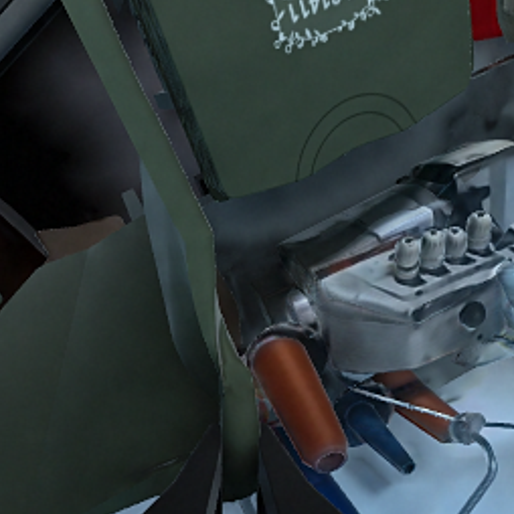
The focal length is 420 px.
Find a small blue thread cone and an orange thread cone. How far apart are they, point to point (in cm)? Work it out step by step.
Small blue thread cone: at (387, 444), depth ~ 60.6 cm
Orange thread cone: at (280, 357), depth ~ 51.2 cm
Offset in the image plane ~ 21.2 cm
Depth offset = 60.6 - 51.2 = 9.4 cm
Straight-line distance = sqrt(offset in the image plane**2 + depth offset**2) = sqrt(21.2**2 + 9.4**2) = 23.2 cm
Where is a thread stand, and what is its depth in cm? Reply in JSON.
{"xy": [462, 423], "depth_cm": 44.7}
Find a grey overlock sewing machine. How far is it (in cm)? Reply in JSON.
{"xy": [391, 302], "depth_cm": 44.4}
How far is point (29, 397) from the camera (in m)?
0.18
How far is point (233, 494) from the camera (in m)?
0.10
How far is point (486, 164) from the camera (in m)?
0.52
